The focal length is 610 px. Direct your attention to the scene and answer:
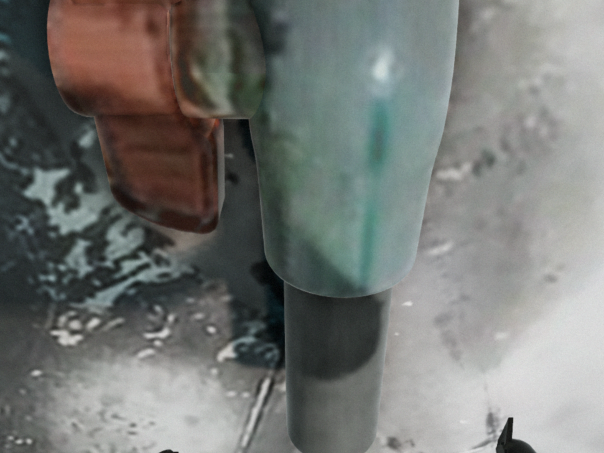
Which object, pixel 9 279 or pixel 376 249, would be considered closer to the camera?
pixel 376 249

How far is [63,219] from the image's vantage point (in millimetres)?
134

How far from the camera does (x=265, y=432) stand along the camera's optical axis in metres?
0.17

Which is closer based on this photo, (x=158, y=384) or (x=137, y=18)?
(x=137, y=18)

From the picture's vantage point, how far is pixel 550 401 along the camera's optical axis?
0.17m

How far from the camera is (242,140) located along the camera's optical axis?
12.4cm

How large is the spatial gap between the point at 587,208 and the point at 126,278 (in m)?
0.11

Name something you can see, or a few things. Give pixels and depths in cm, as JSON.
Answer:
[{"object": "pipe valve", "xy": [329, 183], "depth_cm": 9.2}]

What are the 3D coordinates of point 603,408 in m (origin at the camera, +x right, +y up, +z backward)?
(0.084, -0.051, -0.169)

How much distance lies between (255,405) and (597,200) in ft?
0.33

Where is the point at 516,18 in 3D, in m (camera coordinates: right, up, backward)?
(0.039, 0.038, -0.110)

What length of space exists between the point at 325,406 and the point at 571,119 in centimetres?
7.7

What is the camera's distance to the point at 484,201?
13.2 cm

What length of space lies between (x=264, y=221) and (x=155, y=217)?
19 mm

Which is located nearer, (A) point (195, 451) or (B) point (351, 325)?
(B) point (351, 325)

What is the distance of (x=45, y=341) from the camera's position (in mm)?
154

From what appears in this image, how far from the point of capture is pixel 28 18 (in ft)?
0.36

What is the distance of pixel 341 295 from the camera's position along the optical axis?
0.11m
